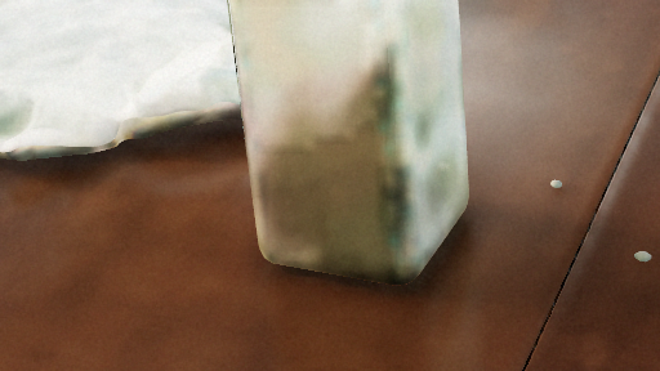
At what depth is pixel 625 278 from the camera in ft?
1.60

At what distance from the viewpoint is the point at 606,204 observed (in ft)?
1.69

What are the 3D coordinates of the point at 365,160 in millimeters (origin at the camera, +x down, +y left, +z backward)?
(-6, -8, -474)

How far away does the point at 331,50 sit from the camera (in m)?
0.46

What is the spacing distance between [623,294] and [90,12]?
0.20 m

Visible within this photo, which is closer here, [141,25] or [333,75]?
[333,75]

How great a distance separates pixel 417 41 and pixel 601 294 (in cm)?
7.3

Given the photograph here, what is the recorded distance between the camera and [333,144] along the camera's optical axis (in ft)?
1.56

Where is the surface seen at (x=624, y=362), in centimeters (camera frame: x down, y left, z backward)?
(3.9, -6.5, -45.9)

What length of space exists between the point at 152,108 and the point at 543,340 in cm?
13.9

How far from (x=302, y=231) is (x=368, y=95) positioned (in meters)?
0.04

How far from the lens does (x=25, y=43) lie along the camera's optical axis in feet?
1.94

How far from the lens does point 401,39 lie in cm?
46.1

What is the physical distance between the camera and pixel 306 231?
493 millimetres

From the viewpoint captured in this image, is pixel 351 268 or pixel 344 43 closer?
pixel 344 43

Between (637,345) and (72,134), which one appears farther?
(72,134)

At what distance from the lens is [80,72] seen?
0.58m
